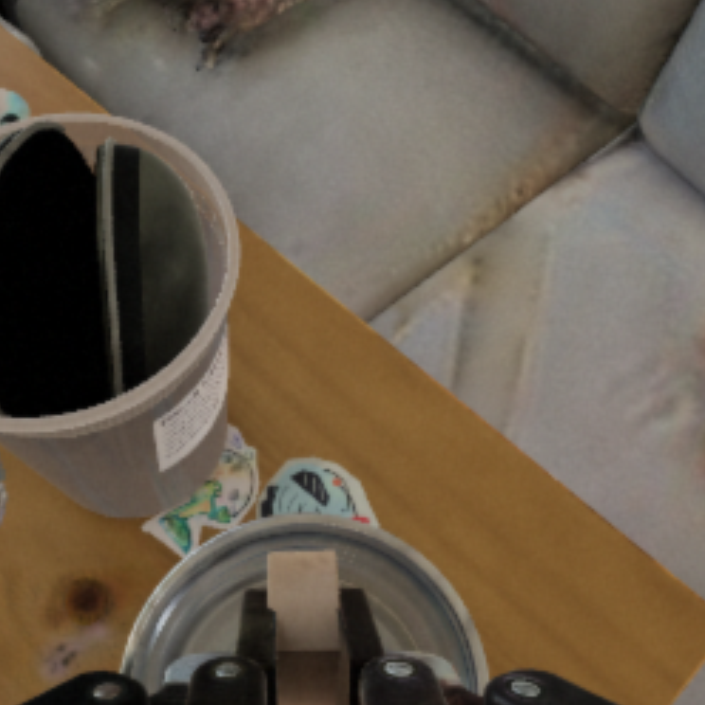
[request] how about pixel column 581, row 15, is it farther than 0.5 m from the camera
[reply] Yes
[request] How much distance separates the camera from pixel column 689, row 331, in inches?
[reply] 41.8
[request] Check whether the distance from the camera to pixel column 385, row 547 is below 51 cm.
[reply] Yes
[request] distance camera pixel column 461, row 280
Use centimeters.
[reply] 110.9
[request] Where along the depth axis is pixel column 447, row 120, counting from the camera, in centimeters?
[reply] 121.1
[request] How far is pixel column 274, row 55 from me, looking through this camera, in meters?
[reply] 1.269
